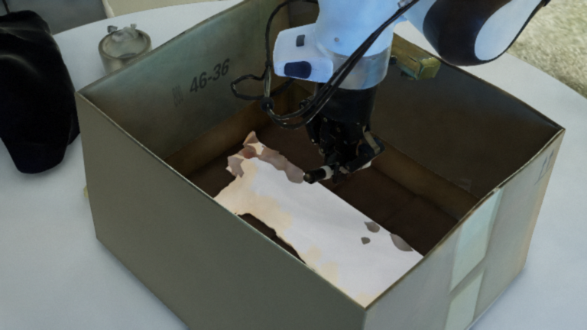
Query: Looking at this photo, what's the depth of point [224, 87]?
(1) 524 millimetres (2) 1093 millimetres
Result: 2
Query: Determine whether point [171, 260] is positioned farther from the camera than point [114, 24].
(1) Yes (2) No
Result: 2
Query: How far off is point [427, 272] from whoever took this picture?
(1) 750 millimetres (2) 1469 millimetres (3) 383 millimetres
Result: 1
Query: Estimate the real-world distance between point [201, 3] and point [427, 272].
(1) 1573 millimetres (2) 939 millimetres
Result: 2
Query: What depth would a depth sensor at the camera report for point [201, 3]?
(1) 1522 millimetres (2) 908 millimetres
Result: 1
Query: what's the real distance point [224, 87] to point [95, 242]
(1) 291 millimetres (2) 638 millimetres
Result: 1
Query: Depth estimate for point [95, 242], please.
(1) 1801 millimetres (2) 1095 millimetres (3) 2961 millimetres (4) 4868 millimetres
Result: 2
